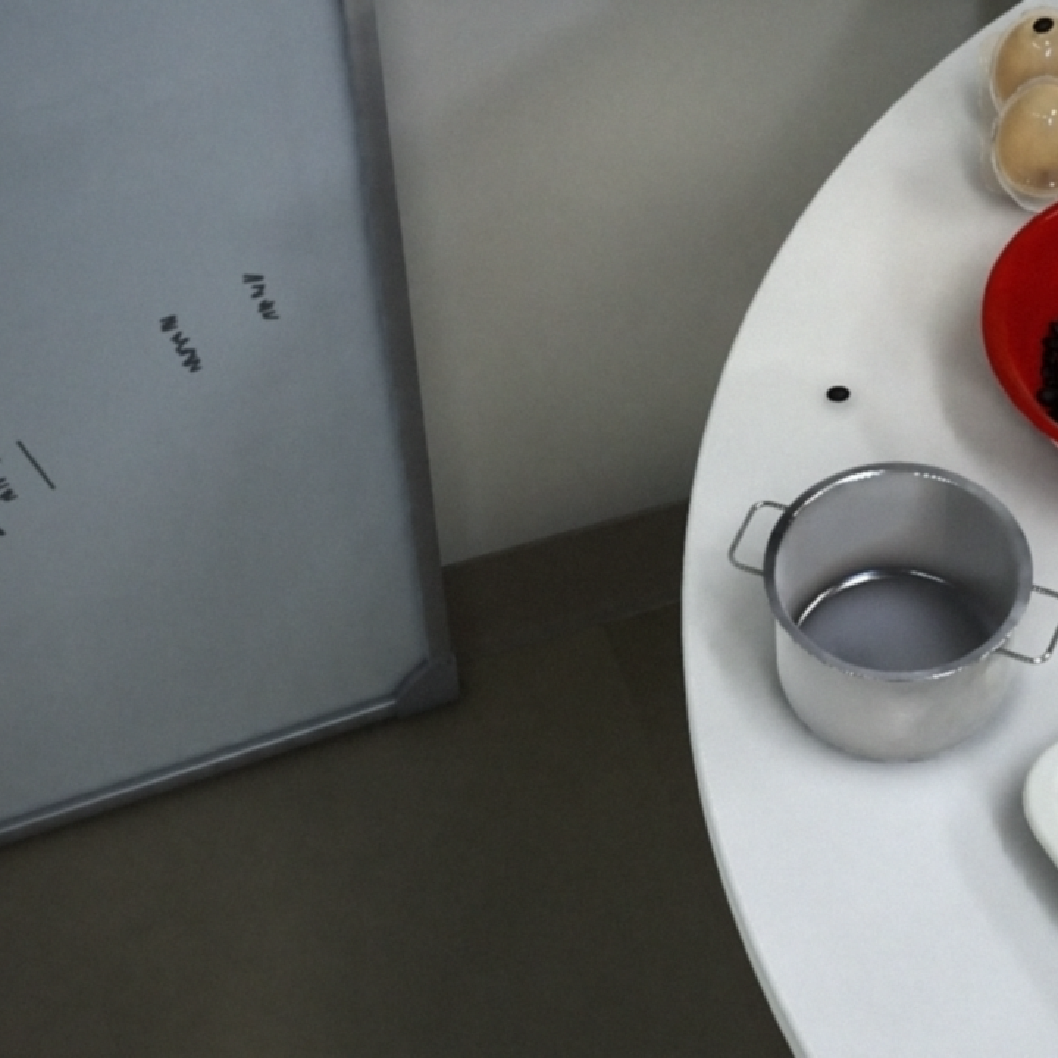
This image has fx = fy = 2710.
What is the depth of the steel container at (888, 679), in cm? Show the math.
Physical span: about 11.2 cm
Edge pixels: (851, 468), (966, 740)
Apparent span = sqrt((966 - 851)^2 + (740 - 468)^2) = 295 px
Distance = focal length * physical span / apparent span = 2710 * 11.2 / 295 = 102.9 cm
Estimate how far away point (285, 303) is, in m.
1.600
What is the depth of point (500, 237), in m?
1.657
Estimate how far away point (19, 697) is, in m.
1.773
